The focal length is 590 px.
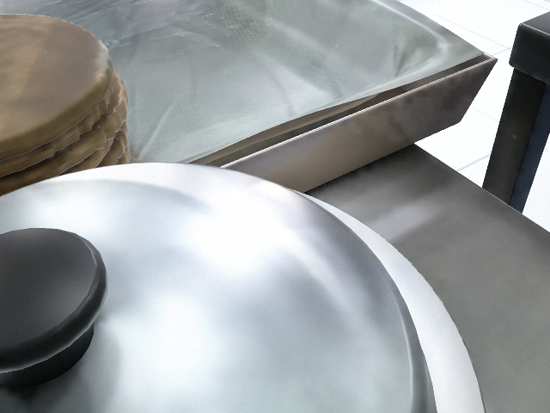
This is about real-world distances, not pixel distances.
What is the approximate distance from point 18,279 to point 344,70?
0.817 ft

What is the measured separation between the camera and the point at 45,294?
11.4 centimetres

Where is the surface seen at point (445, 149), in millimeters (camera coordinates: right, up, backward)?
(534, 179, -1840)

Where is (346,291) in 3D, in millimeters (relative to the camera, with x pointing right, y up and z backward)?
(18, -21, -144)

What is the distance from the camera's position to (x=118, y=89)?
0.26 metres

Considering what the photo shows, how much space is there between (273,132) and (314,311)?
144 mm

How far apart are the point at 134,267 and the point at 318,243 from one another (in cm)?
4.8

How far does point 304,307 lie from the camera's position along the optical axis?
0.452 feet

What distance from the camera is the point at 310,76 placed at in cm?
33.8

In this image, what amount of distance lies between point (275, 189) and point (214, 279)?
4.4 centimetres

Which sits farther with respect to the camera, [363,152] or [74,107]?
[363,152]

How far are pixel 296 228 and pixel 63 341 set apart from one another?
0.07m

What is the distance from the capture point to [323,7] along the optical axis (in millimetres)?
351

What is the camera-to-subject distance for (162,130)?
0.30m

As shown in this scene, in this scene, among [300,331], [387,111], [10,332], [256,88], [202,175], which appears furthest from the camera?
[256,88]

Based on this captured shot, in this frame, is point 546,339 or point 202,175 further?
point 546,339

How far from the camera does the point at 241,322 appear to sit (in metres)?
0.13

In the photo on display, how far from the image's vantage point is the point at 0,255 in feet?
0.40

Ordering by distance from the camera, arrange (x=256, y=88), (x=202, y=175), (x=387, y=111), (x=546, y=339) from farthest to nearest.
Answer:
(x=256, y=88) → (x=387, y=111) → (x=546, y=339) → (x=202, y=175)

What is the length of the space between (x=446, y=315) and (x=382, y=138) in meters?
0.13

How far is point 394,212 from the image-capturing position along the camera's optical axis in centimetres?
26.5

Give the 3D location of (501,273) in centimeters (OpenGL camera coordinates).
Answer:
(9.1, -2.7, -23.6)
